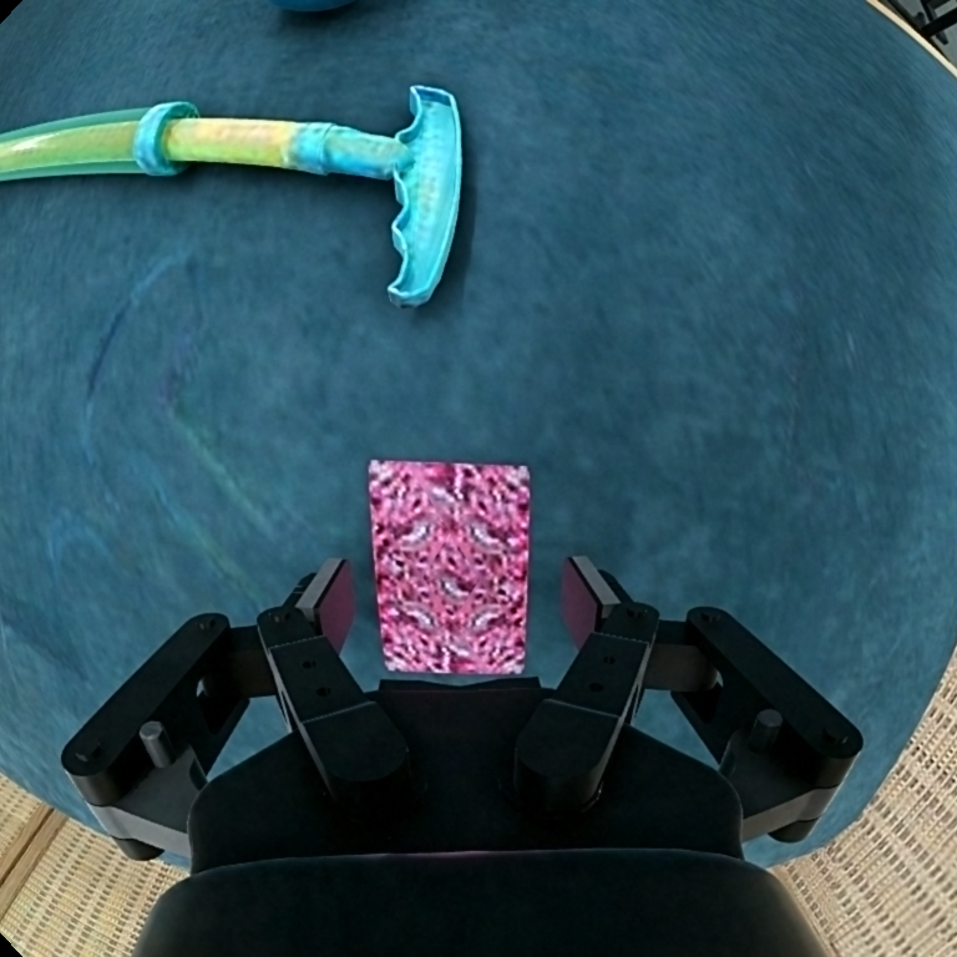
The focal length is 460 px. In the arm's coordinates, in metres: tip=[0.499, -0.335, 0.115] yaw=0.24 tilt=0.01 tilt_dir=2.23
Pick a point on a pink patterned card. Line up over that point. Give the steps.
Pink patterned card: pixel (418, 514)
Where the gripper would land: (457, 563)
Offset right in the picture ≈ -0.014 m
Offset up in the picture ≈ 0.020 m
Picture right, in the arm's axes = (cos(yaw), sin(yaw)) = (cos(0.24), sin(0.24)) = (0.971, 0.238)
Picture up, in the arm's axes = (-sin(yaw), cos(yaw)) = (-0.238, 0.971)
Move = offset right × picture right + offset up × picture up = -0.014 × (0.971, 0.238) + 0.020 × (-0.238, 0.971) = (-0.018, 0.016) m
New position = tip + move = (0.499, -0.335) + (-0.018, 0.016) = (0.481, -0.319) m
Distance to move = √((-0.018)² + 0.016²) = 0.024 m
Lined up already (within 0.02 m)? 0.024 ≥ 0.02, so no
